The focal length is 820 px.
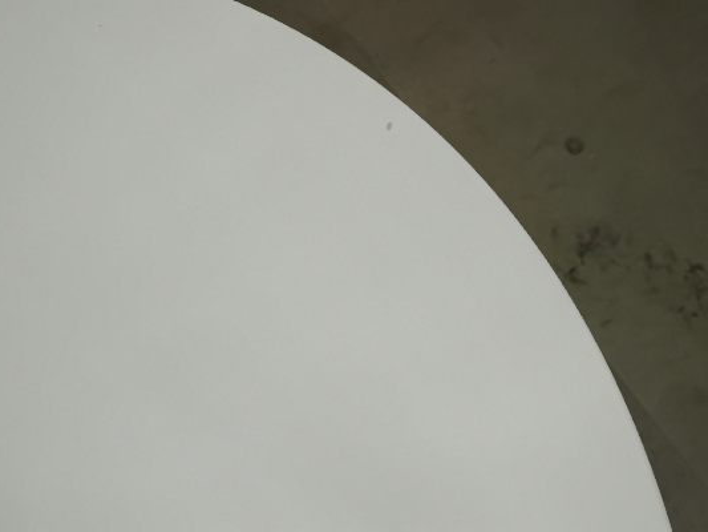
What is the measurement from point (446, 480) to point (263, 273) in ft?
0.469

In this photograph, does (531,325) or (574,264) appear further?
(574,264)

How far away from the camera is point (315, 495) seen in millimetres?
378

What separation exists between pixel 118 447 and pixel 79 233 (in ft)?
0.417

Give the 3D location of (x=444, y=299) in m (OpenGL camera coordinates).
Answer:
(0.047, -0.018, -0.433)

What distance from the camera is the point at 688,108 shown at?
1452mm

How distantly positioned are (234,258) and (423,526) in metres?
0.169

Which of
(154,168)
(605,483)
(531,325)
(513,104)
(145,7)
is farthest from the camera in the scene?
(513,104)

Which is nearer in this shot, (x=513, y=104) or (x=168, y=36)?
(x=168, y=36)

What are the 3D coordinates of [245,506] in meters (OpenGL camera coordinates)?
(-0.050, -0.109, -0.374)

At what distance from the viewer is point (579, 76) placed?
1.487m

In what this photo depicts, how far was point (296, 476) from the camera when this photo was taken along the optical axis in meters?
0.382

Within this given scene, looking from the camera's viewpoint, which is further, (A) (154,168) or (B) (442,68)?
(B) (442,68)

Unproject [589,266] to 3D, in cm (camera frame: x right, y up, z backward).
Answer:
(36.1, -0.1, -127.9)

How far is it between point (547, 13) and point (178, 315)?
1.332 metres

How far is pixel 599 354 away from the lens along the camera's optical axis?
419 mm

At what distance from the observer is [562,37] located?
1.537 m

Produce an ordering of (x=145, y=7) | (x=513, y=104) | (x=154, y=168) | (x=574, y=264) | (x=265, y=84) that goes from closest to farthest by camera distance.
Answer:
1. (x=154, y=168)
2. (x=265, y=84)
3. (x=145, y=7)
4. (x=574, y=264)
5. (x=513, y=104)

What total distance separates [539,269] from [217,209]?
0.180m

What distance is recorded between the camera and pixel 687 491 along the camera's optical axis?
1.100 meters

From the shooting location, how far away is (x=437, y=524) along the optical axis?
373mm

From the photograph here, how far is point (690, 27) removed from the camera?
1558mm

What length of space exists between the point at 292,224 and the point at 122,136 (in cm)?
12.0
